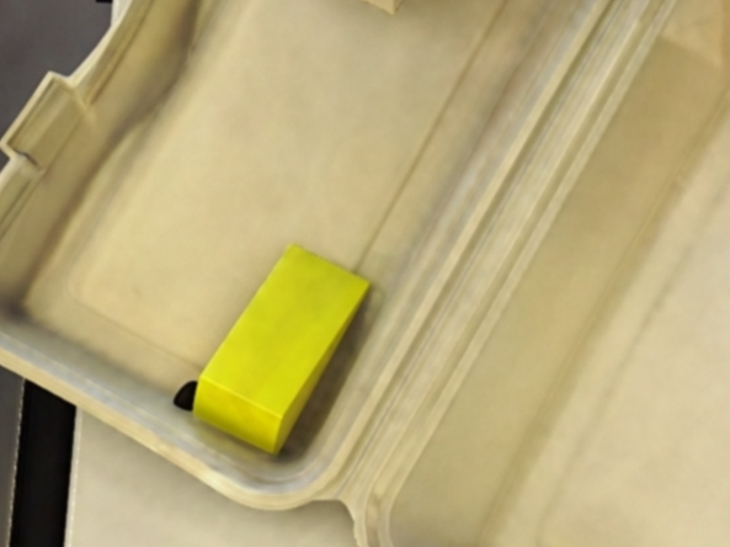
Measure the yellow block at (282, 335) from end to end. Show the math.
Real span ≈ 6.6 cm
Edge pixels: (229, 433), (324, 259)
Apparent span = √((324 − 229)² + (433 − 259)²) = 198 px
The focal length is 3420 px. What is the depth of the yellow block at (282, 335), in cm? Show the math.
Distance = focal length × real span / apparent span = 3420 × 6.6 / 198 = 114.0 cm
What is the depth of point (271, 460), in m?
1.07
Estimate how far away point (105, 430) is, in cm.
109.2
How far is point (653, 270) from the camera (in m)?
1.09
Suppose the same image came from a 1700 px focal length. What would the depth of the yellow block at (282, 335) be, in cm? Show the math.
Distance = focal length × real span / apparent span = 1700 × 6.6 / 198 = 56.7 cm
